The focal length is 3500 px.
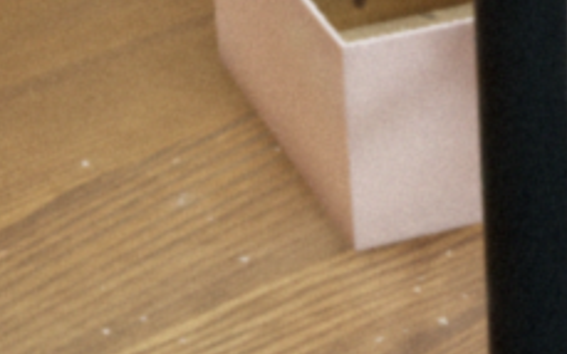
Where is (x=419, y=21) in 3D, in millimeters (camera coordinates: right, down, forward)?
(65, -74, 1663)

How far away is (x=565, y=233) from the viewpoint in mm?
926

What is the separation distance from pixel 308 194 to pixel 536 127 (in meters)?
0.639

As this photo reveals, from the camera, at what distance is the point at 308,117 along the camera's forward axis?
1517 mm

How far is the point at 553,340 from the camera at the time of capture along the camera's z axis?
0.940 metres

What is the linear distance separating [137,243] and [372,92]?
13.0 centimetres

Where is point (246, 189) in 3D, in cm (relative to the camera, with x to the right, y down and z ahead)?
(-1.6, 0.5, 154.6)

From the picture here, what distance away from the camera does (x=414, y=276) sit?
1481 millimetres

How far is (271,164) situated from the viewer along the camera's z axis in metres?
1.563

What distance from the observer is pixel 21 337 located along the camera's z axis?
4.774 ft

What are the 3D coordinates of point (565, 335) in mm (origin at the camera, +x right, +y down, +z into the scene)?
(76, 43, 942)

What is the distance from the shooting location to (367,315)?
1457 millimetres

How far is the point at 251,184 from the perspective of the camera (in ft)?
5.084

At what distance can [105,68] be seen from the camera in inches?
64.72
